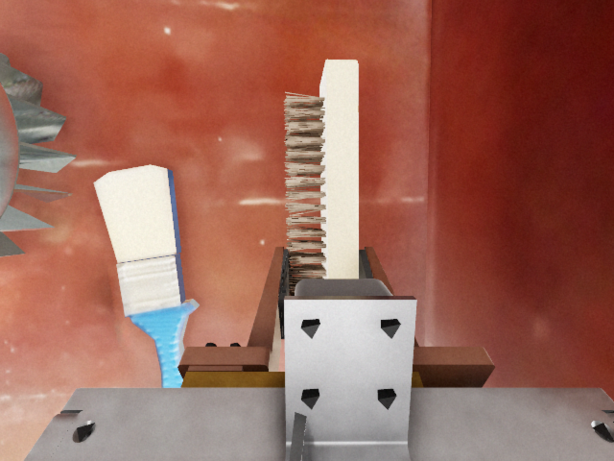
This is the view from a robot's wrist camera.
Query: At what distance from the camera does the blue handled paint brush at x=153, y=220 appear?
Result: 17.1 cm
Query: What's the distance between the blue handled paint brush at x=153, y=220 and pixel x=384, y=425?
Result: 16.4 cm
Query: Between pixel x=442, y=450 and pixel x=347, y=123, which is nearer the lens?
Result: Pixel x=442, y=450
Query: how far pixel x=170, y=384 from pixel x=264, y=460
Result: 14.7 cm
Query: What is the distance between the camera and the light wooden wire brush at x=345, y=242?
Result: 13.6 cm
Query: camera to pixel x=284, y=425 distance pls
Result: 6.7 cm
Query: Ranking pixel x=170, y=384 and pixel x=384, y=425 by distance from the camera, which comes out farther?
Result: Pixel x=170, y=384
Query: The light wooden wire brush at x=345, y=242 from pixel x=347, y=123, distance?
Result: 5.7 cm
